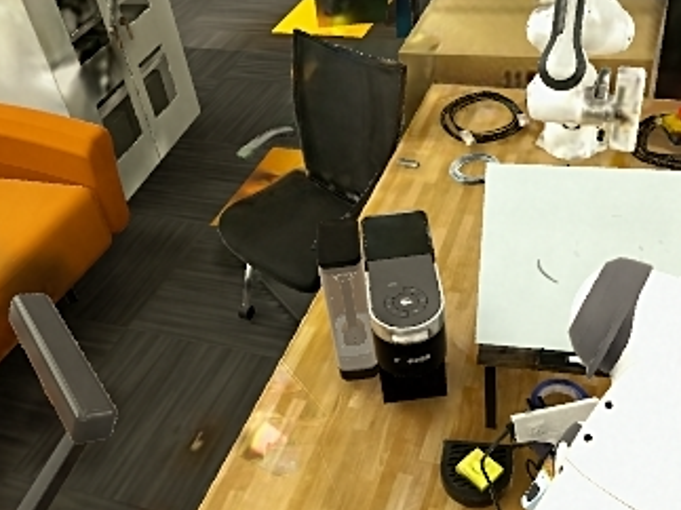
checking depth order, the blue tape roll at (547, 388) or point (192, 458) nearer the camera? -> blue tape roll at (547, 388)
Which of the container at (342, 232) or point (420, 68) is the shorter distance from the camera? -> container at (342, 232)
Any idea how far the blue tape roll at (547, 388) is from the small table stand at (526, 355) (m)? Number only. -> 0.14
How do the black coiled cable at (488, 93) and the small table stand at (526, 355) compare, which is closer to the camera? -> small table stand
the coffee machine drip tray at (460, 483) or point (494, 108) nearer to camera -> coffee machine drip tray at (460, 483)
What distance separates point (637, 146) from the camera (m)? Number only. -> 1.93
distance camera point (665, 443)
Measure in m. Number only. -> 0.52
